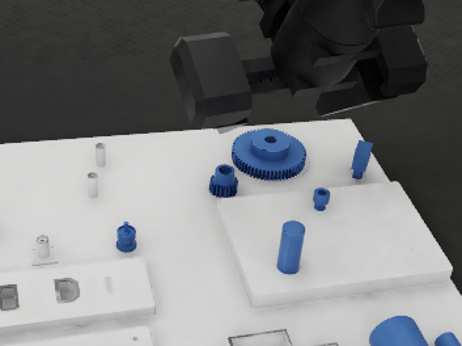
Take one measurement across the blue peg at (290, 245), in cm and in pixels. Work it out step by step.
Physical size ≈ 3.8 cm
Edge pixels: (286, 273), (295, 220)
Size in pixels = √((295 - 286)² + (273 - 220)²) = 54 px
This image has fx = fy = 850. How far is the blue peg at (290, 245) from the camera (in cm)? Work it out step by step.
Depth = focal length × physical size / size in pixels = 850 × 3.8 / 54 = 59.8 cm
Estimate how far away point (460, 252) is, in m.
0.656
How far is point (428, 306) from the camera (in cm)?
59.6
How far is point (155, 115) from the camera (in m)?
0.753
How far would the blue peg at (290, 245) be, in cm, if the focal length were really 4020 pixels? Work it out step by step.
Depth = focal length × physical size / size in pixels = 4020 × 3.8 / 54 = 282.9 cm
